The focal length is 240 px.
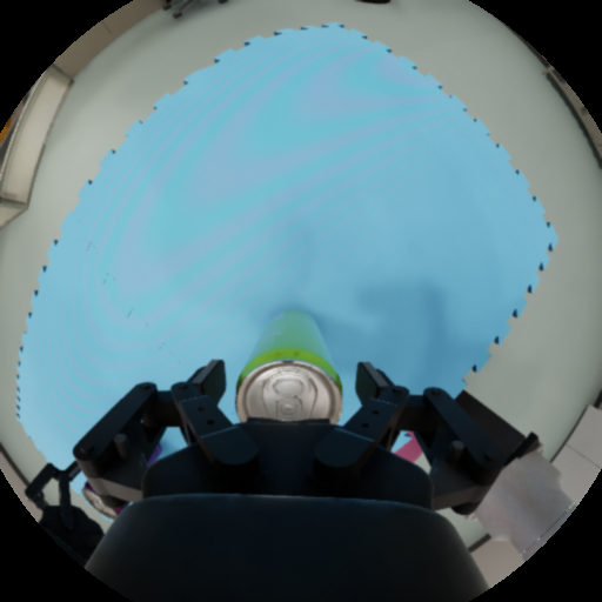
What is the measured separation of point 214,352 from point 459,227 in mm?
333

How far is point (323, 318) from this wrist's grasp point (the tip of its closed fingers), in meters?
0.112

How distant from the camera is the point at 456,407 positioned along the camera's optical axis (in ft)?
0.253

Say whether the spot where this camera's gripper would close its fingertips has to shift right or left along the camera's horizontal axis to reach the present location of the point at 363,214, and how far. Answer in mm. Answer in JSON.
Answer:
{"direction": "right", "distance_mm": 75}

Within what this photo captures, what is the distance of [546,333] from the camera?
2.365ft

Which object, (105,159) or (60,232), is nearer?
(105,159)

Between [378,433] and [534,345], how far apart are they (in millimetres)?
1278

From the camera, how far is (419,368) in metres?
0.263

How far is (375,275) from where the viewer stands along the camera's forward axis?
0.812 ft

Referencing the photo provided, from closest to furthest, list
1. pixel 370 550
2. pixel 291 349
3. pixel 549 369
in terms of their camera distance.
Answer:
pixel 370 550 → pixel 291 349 → pixel 549 369

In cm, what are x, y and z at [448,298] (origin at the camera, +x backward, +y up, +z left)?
(-25.3, 0.4, -18.1)

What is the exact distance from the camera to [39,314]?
239 mm

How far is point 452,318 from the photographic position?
10.09 inches

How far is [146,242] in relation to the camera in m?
0.235

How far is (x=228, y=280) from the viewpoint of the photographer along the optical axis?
24.4cm

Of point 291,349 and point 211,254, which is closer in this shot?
point 291,349

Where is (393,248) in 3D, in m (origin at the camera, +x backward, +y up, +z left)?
(-0.244, 0.058, -0.102)

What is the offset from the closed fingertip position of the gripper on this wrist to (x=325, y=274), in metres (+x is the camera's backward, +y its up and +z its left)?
(-0.098, 0.074, -0.032)

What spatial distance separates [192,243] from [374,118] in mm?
268

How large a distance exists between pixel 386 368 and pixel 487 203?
27.0 cm

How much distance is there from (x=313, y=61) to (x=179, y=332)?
1.325 feet

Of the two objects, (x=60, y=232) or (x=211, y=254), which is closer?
(x=211, y=254)

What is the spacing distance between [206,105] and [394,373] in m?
0.415

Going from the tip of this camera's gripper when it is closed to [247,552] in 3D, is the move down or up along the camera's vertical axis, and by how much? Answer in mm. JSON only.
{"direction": "up", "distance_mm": 21}

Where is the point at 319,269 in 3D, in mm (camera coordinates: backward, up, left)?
(-245, 32, -19)

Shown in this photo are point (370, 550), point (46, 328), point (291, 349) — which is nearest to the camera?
point (370, 550)

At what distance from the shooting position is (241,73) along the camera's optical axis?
8.23 inches
